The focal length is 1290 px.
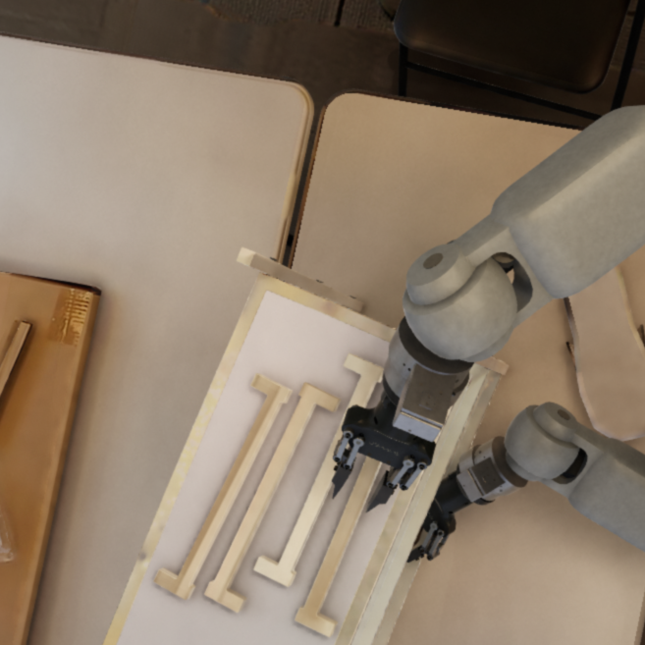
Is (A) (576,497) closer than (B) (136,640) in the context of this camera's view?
No

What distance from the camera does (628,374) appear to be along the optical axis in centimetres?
182.8

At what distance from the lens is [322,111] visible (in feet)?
6.649

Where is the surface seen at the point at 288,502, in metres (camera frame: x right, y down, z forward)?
(-0.037, 0.195, 1.405)

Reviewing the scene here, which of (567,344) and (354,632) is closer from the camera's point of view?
(354,632)

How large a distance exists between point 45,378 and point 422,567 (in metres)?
0.653

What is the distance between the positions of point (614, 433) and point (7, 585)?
3.128 feet

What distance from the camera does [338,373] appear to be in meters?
1.403

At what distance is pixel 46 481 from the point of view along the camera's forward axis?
2016 mm

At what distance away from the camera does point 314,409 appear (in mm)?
1406

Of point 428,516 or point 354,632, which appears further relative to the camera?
point 428,516

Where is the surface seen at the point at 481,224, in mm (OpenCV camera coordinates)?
(136, -84, 1106)

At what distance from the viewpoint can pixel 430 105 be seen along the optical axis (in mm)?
1994

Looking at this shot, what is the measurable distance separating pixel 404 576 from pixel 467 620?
13.1 cm

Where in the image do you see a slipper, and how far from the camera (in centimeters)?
[621,366], 183.4 centimeters

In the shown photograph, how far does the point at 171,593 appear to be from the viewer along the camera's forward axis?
4.667 ft

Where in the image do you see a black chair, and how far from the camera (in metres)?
(570, 10), 2.262 metres

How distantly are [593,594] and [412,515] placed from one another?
0.416m

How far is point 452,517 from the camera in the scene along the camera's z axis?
5.835 feet
